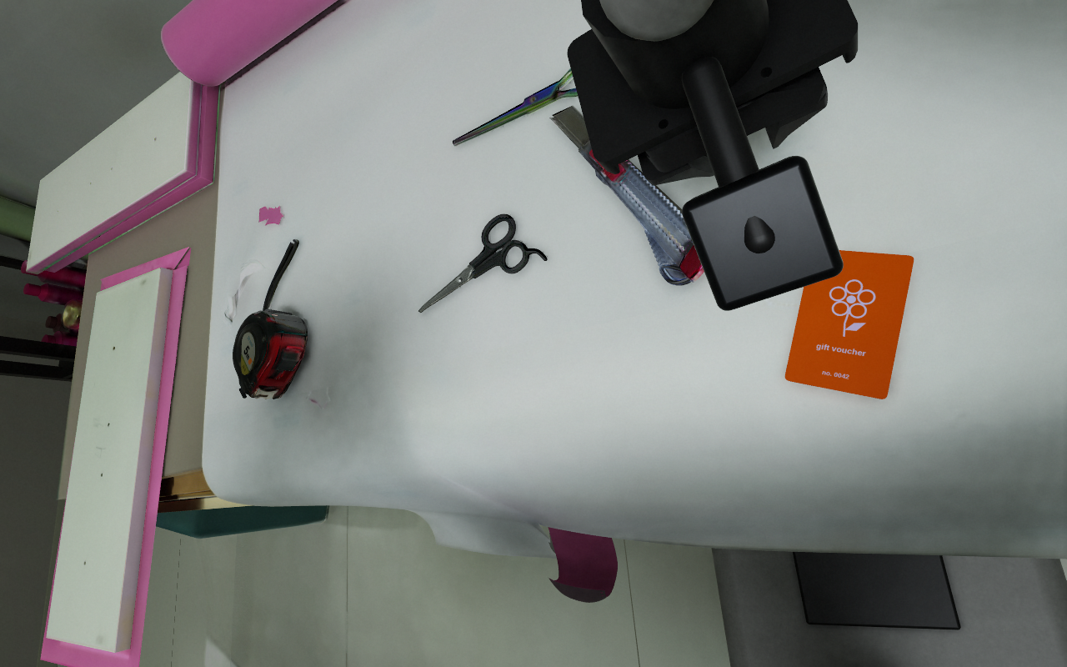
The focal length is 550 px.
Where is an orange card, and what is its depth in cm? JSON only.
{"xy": [834, 344], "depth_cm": 33.3}
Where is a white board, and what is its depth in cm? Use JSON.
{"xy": [121, 442], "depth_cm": 69.6}
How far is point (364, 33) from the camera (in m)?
0.63
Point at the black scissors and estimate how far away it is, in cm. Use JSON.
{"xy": [488, 254], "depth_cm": 47.3}
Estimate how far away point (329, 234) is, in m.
0.59
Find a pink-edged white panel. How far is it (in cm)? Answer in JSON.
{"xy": [206, 150], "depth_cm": 73.8}
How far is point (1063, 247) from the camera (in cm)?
29.0
